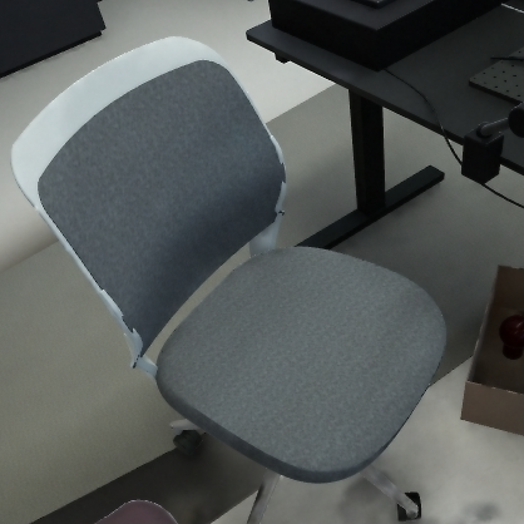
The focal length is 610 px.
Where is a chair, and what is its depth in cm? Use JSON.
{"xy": [261, 380], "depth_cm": 108.8}
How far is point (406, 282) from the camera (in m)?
1.192
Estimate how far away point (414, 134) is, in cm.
227.6
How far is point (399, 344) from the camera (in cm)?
110.5
